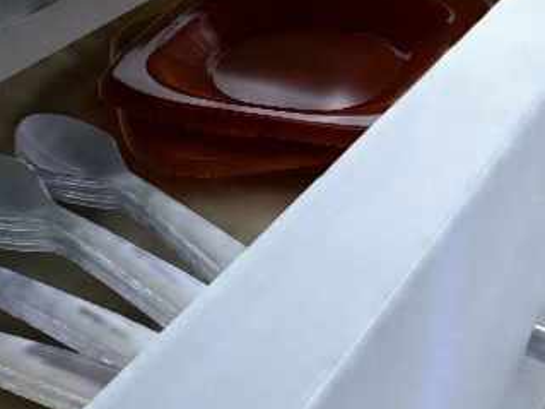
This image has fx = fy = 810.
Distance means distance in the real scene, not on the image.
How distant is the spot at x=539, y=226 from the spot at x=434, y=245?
Roughly 67 millimetres in a straight line.
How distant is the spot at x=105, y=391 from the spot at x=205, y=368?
Roughly 10 millimetres in a straight line.
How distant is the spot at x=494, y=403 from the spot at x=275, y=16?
Roughly 260 millimetres in a straight line.
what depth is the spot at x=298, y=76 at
About 350 millimetres from the camera.
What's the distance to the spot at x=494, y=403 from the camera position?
Its depth is about 180 millimetres.
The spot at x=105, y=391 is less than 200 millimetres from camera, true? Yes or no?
Yes.
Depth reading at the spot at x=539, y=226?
Close to 160 millimetres.
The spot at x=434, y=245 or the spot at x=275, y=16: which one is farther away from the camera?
The spot at x=275, y=16, it's more distant.
